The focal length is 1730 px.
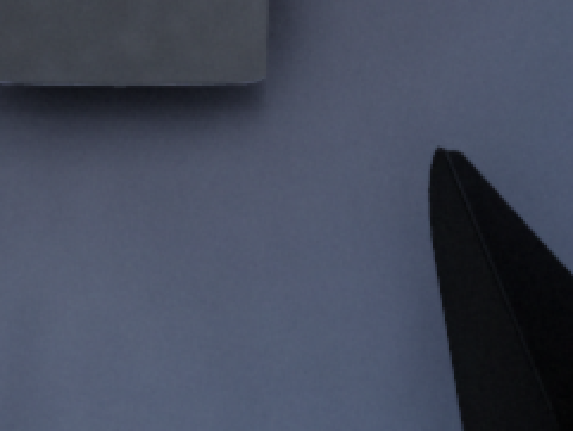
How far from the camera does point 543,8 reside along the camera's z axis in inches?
6.99

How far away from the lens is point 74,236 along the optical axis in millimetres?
176

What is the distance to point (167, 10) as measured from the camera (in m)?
0.166

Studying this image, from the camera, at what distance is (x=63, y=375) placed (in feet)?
0.573

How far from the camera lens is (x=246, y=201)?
17.6cm

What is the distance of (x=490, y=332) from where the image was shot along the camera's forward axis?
0.364ft

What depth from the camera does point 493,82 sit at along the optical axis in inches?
6.97

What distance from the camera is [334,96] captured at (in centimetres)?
17.7

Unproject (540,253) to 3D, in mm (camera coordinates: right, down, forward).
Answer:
(16, 2, 113)

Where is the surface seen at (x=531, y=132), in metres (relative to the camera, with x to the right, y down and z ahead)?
(0.024, -0.008, 0.177)

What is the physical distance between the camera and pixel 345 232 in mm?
176

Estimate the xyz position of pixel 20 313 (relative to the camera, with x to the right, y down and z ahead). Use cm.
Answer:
(-2.7, 1.0, 17.5)
